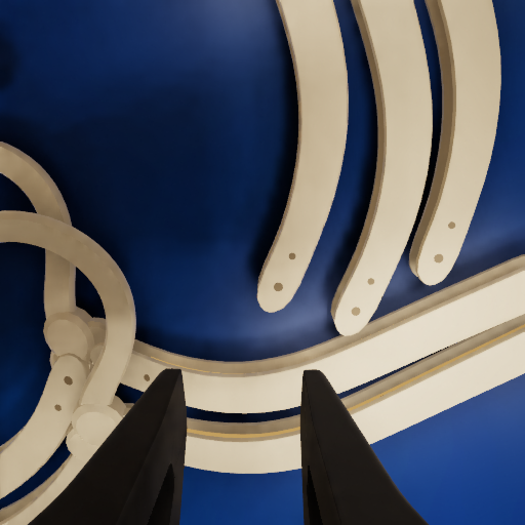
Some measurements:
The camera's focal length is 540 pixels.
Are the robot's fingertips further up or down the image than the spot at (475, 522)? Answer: up
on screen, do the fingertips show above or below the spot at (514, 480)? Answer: above
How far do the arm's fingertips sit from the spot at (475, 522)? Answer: 11.4 cm
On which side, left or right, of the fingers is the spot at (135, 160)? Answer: left
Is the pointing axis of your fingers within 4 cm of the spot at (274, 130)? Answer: yes
